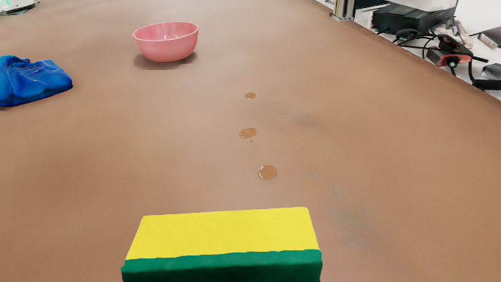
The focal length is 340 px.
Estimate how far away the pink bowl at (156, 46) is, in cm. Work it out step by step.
Physical size ≈ 12.1 cm
Opposite edges: (135, 41), (196, 41)
Size in the image = 196 − 135 = 61 px
Depth = focal length × physical size / size in the image = 340 × 12.1 / 61 = 67.4 cm
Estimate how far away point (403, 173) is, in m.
0.397
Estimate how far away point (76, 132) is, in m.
0.508
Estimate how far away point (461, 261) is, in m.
0.299
